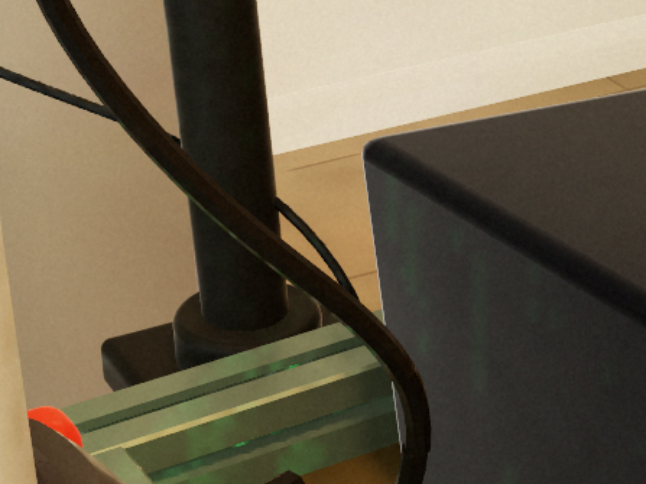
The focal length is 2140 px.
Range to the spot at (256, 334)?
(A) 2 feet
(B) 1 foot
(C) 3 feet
(C) 3 feet

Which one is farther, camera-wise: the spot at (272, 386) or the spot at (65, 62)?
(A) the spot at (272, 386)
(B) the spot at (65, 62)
(B) the spot at (65, 62)

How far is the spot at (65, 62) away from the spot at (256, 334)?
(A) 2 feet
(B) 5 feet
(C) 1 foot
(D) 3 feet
(A) 2 feet

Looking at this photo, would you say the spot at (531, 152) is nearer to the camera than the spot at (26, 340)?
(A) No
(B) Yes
(B) Yes

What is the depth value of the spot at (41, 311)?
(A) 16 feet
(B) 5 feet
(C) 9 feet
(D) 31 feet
(B) 5 feet

